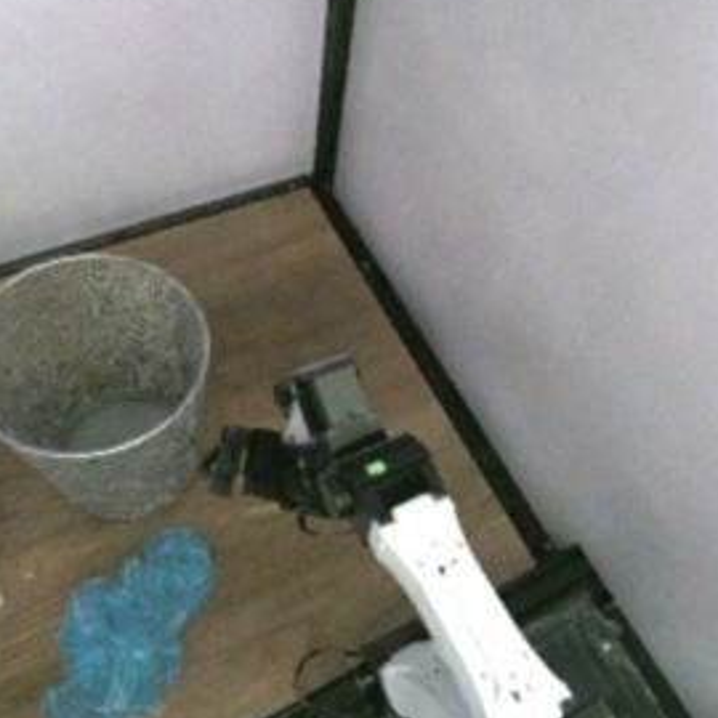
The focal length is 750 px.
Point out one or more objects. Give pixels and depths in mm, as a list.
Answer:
- grey mesh trash bin (158, 432): 729 mm
- blue trash bag (136, 663): 787 mm

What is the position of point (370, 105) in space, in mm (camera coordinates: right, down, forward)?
(19, -363, 1092)

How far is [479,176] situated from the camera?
2.956 ft

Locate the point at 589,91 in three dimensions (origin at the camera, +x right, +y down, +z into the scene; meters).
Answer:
(0.212, -0.245, 0.688)

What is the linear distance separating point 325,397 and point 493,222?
0.40m

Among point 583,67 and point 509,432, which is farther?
point 509,432

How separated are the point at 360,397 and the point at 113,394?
0.52m

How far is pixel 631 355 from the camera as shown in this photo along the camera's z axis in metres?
0.76

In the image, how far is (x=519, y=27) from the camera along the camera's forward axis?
74.5 cm

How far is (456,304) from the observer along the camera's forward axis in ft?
3.51

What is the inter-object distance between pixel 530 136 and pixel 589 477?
0.41 metres

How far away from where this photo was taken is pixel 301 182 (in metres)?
1.29

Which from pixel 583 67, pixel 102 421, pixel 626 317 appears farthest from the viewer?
pixel 102 421

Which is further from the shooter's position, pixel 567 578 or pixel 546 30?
pixel 567 578

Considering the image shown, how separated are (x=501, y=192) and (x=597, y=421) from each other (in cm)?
28.7

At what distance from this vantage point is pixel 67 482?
80.5cm

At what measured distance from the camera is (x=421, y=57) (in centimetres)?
92.6

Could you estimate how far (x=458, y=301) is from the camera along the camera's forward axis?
1.06 m
